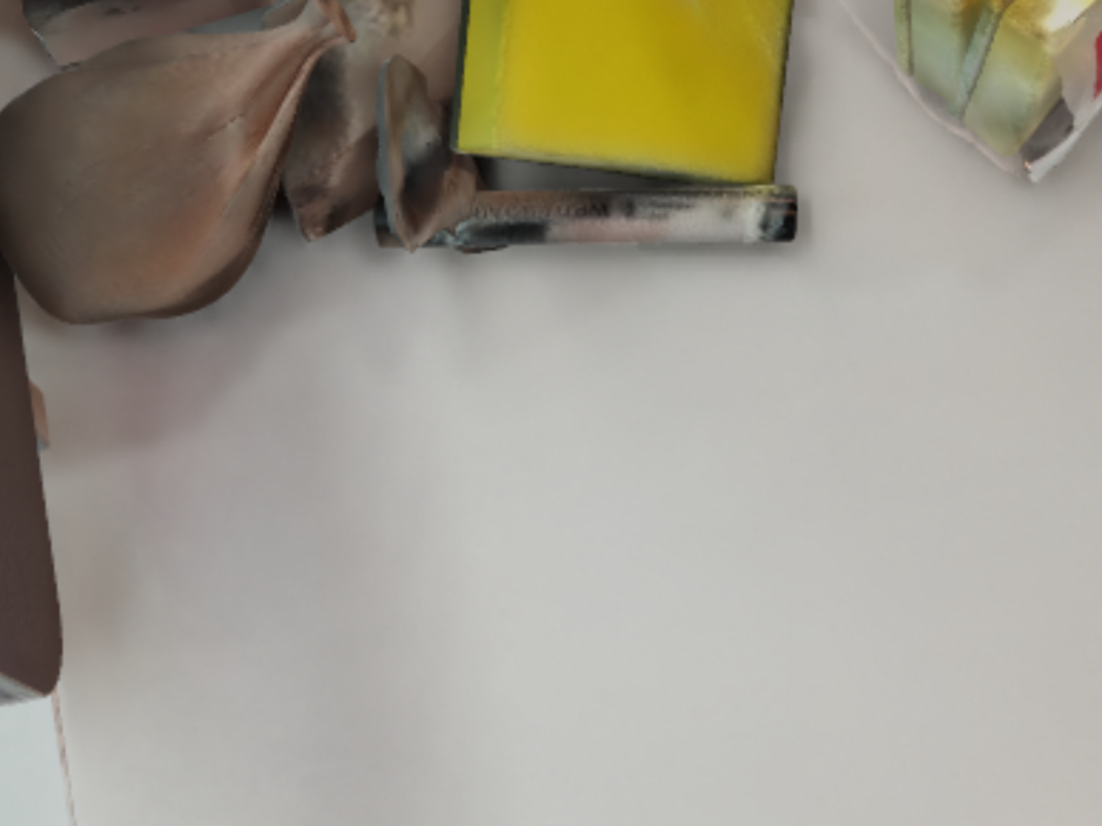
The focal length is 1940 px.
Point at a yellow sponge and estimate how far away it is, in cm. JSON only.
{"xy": [590, 9], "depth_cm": 56.6}
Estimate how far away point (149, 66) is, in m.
0.560
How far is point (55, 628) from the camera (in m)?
0.587
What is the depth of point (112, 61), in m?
0.567
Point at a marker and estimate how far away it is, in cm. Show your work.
Location: (548, 217)
Endpoints: (470, 218), (796, 213)
Span in the image = sqrt((796 - 470)^2 + (218 - 213)^2) = 326 px
Real span: about 10.1 cm
Distance = focal length * real span / span in the image = 1940 * 10.1 / 326 = 60.1 cm
